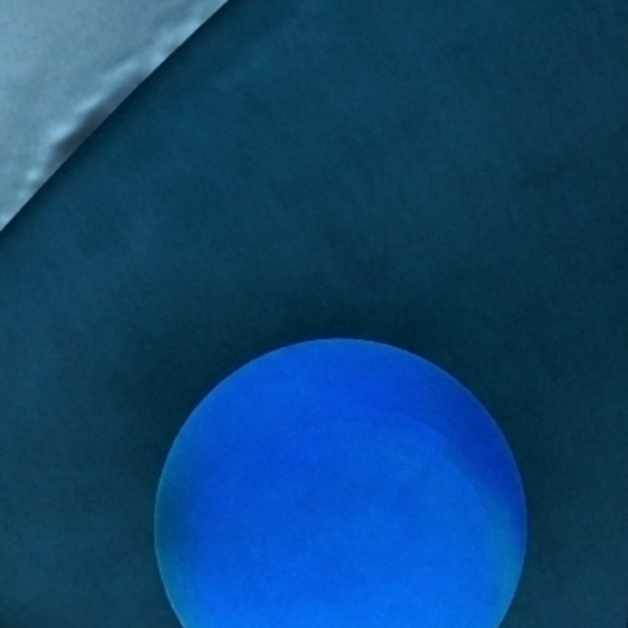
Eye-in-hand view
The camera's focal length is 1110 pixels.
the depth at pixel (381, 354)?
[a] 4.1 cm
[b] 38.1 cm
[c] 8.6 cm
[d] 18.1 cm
[d]
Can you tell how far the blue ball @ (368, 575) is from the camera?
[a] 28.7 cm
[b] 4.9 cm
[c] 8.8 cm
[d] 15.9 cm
[d]
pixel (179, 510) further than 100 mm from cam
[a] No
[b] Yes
[b]
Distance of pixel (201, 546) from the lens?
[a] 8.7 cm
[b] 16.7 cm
[b]
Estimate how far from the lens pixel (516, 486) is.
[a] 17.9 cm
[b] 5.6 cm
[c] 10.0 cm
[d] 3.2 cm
[a]
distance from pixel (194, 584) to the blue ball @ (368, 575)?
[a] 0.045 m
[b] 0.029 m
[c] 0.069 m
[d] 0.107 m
[b]
